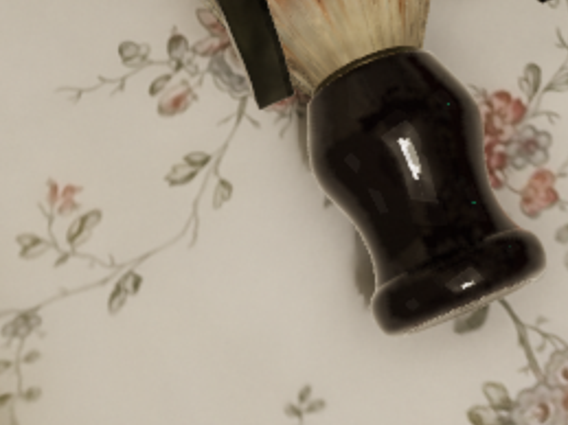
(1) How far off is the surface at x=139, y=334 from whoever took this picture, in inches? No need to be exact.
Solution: 9 inches
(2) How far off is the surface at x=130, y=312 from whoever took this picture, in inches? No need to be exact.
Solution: 9 inches
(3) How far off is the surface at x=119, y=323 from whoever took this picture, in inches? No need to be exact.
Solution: 9 inches
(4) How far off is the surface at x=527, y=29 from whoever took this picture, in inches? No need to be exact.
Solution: 9 inches
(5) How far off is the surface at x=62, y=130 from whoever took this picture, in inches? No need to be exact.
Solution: 10 inches
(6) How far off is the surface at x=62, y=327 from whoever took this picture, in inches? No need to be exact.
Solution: 9 inches
